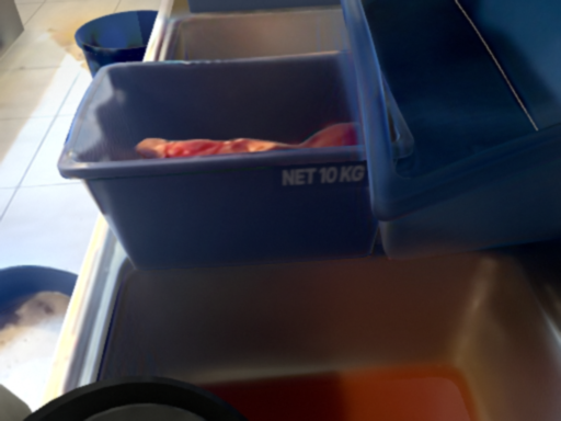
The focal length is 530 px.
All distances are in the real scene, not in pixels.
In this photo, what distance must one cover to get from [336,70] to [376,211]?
14.89 inches

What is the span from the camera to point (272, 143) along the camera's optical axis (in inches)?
27.68

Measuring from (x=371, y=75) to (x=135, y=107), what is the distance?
372 millimetres

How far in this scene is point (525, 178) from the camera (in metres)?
0.42

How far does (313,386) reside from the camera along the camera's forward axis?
0.82 metres

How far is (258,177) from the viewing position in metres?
0.56

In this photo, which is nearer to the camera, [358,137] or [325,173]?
[325,173]

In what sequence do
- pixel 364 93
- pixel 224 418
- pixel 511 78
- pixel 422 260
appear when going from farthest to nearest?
pixel 422 260
pixel 511 78
pixel 364 93
pixel 224 418

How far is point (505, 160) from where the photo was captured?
0.37 meters

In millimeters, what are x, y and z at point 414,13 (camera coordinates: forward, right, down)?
(816, 208, -304)

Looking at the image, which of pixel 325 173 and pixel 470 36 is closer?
pixel 325 173

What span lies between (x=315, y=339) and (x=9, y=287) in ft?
2.23

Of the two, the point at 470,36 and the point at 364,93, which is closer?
the point at 364,93

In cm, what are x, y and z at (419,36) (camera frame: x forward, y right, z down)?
(76.1, 20.0, -25.1)

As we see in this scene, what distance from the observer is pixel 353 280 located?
2.328ft

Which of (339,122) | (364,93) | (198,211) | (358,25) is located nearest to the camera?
(364,93)

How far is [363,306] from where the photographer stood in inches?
29.35

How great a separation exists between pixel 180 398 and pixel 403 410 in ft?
2.45

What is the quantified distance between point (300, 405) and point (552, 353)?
1.229 feet

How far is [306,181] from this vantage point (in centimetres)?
56.7

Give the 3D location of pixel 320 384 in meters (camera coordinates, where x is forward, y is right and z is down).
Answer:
(0.823, 0.062, 0.271)

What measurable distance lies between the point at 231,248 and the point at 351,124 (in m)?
0.24

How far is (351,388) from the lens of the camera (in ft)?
2.68
